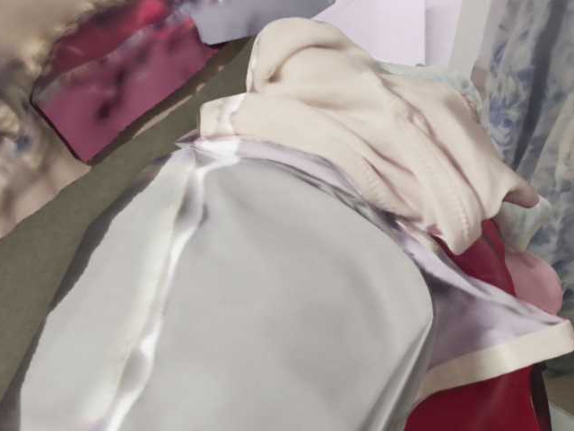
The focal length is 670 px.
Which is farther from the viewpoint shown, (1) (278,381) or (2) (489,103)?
(2) (489,103)

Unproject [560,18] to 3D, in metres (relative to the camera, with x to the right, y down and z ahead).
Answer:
(0.536, -0.387, 1.296)

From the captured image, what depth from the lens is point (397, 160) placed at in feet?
0.899

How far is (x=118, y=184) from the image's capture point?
0.292 meters

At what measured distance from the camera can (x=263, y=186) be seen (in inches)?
9.52

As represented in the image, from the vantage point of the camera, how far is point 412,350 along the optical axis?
200mm

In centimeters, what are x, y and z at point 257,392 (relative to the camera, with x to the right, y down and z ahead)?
(-0.8, 5.1, 19.3)

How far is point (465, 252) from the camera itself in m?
0.302

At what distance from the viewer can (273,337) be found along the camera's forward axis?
197mm

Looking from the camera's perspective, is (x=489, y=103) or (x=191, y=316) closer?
(x=191, y=316)

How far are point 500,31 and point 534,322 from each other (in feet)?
4.163

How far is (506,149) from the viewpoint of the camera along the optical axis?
1.510m

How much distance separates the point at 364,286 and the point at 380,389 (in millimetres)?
30

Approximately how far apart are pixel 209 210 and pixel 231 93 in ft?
0.406

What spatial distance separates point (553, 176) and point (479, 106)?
109.4 centimetres

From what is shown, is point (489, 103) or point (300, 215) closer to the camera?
point (300, 215)

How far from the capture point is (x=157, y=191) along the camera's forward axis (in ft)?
0.792
